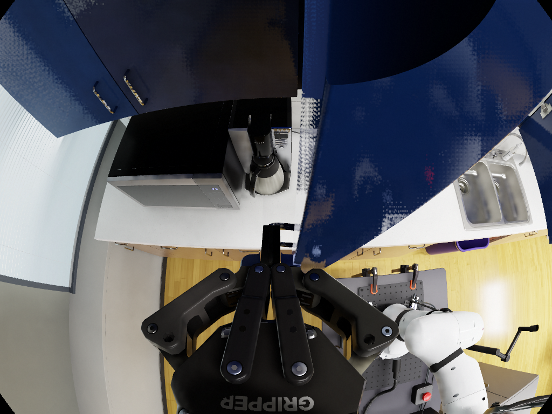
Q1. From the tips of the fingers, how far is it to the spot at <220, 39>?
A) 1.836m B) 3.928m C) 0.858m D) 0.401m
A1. D

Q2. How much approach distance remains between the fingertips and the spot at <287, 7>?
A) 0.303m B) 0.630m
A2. A

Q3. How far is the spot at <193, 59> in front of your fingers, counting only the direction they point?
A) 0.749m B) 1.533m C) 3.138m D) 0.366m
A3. D

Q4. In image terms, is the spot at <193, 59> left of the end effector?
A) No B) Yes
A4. B

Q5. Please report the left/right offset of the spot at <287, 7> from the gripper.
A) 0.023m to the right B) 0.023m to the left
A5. A

